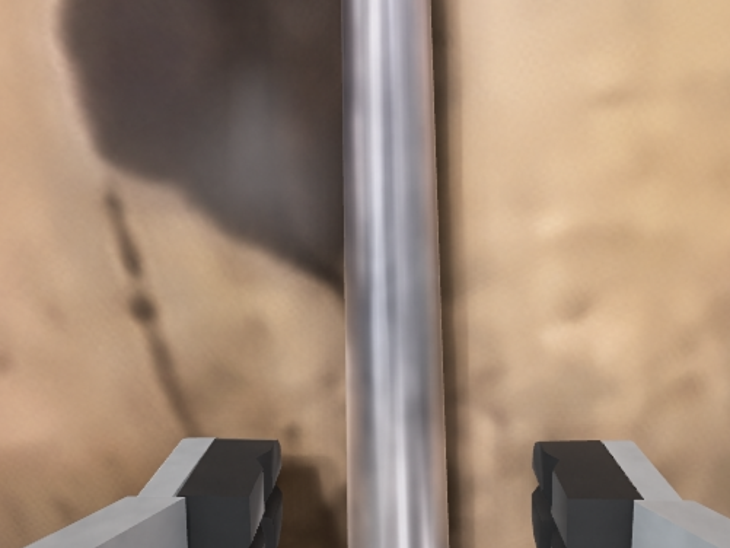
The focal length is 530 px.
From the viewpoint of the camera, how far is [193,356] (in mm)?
96

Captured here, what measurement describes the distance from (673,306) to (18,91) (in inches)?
4.38

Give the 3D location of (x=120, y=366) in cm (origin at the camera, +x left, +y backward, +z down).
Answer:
(4.2, -9.7, 1.6)

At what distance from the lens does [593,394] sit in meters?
0.092

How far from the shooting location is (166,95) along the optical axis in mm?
88

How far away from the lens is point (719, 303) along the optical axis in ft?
0.285

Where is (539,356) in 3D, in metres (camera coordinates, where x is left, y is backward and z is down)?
(-0.030, -0.091, 0.014)

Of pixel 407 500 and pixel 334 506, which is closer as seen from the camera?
pixel 407 500

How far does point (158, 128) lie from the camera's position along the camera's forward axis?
0.088 m

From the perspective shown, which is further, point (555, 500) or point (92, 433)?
point (92, 433)

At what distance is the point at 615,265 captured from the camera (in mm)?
85

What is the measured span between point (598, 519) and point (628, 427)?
0.096 feet

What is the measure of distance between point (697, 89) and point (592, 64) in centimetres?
1.7

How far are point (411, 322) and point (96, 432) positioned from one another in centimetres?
6.4

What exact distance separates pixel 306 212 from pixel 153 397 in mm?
43

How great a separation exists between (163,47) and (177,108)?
0.40 inches

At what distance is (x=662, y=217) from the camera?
0.271 ft

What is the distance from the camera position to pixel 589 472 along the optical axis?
74 mm

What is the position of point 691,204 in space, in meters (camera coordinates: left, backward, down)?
(-0.053, -0.082, -0.011)

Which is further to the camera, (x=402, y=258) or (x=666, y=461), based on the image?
(x=666, y=461)

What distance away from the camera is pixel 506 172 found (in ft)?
0.270
